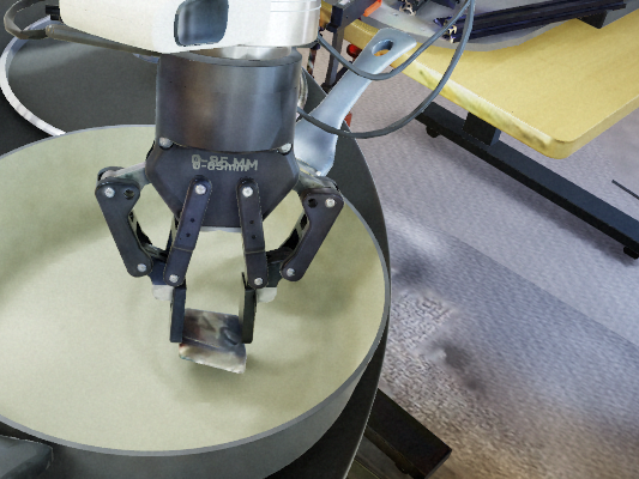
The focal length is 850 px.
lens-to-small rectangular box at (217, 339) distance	503 mm
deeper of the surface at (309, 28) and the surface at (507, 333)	The surface at (507, 333)
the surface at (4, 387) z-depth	488 mm
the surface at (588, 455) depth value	1477 mm
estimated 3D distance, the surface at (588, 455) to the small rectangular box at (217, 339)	1151 mm
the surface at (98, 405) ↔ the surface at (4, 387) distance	56 mm
